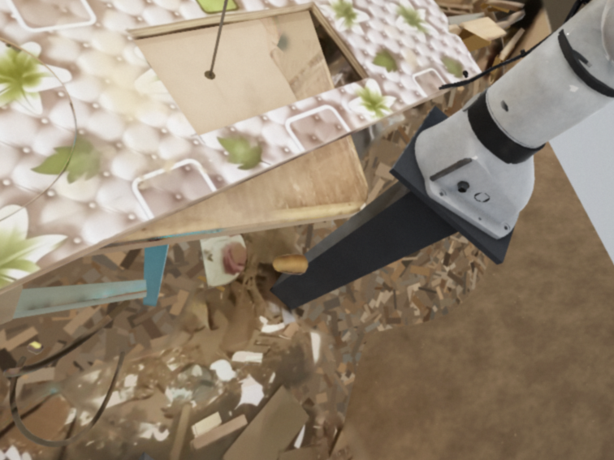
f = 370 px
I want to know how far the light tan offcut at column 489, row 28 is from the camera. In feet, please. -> Estimated at 4.2 feet.
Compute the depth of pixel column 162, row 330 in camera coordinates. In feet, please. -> That's 4.1 feet.
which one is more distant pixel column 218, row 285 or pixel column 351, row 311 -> Pixel column 351, row 311 lies farther out.
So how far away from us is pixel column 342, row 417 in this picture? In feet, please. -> Close to 4.7 feet.
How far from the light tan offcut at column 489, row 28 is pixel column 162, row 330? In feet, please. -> I'd say 5.1 feet.
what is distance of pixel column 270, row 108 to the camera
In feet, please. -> Pixel column 270, row 108 sits about 1.8 feet away.
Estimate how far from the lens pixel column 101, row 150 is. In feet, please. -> Depth: 1.3 feet.
